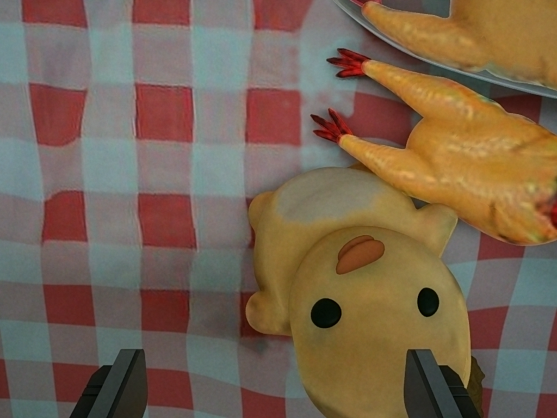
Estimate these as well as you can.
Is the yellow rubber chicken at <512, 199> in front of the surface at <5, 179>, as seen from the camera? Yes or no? yes
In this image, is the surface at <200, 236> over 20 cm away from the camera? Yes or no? yes
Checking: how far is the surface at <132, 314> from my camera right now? 45.4 cm
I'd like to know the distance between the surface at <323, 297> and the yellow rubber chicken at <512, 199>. 12.7 cm
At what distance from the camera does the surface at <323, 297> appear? 26.6 cm
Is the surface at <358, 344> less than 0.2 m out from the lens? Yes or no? no
